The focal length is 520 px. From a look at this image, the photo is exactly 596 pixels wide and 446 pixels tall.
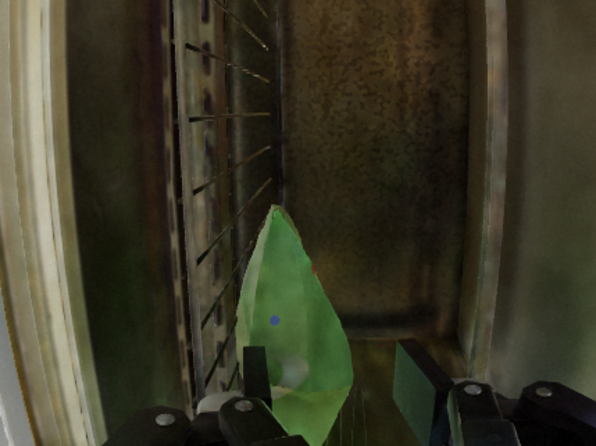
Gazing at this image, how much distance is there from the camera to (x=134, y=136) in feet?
0.57

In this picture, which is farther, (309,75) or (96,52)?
(309,75)

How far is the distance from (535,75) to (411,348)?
121 mm

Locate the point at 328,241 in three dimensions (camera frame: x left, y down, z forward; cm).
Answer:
(-2.0, 1.2, 33.8)

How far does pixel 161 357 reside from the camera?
205mm

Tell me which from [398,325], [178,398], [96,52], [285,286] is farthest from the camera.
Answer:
[398,325]

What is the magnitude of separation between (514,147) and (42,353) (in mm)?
207

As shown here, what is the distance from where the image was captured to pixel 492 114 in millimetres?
210

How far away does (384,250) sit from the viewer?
336 millimetres

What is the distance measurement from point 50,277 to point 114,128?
0.06 meters

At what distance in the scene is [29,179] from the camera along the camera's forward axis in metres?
0.12

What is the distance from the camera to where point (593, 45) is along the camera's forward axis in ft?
0.45

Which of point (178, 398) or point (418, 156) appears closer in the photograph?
point (178, 398)

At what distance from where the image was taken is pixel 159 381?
0.20m

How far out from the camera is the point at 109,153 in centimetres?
15.5

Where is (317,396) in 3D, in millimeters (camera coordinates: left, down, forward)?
(-7, 59, 172)

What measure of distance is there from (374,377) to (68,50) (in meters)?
0.24

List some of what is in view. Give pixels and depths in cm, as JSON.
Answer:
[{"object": "oven rack", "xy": [184, 139], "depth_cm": 12.6}]
